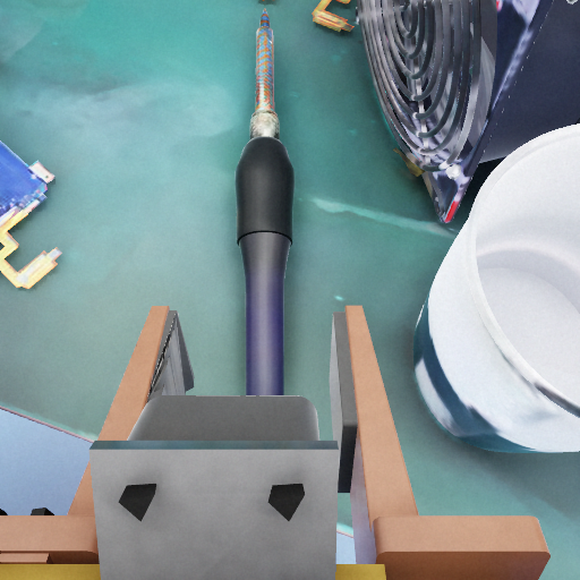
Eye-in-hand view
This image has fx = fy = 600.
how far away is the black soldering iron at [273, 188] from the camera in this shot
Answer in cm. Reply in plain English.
Looking through the camera, the black soldering iron at [273, 188] is about 22.6 cm away.
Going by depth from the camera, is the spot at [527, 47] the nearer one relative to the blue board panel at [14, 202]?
yes
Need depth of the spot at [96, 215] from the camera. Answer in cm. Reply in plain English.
The spot at [96, 215] has a depth from the camera of 24.8 cm.
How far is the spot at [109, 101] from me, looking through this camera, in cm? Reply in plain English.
From where the picture was taken, the spot at [109, 101] is about 27.2 cm away.
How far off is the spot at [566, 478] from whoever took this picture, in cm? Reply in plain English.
The range from the camera to the spot at [566, 478] is 20.5 cm.
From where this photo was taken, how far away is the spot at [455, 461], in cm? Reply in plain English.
The range from the camera to the spot at [455, 461] is 20.8 cm.
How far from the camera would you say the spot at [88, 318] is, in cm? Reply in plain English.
Along the camera's viewing axis, the spot at [88, 318] is 22.9 cm out.
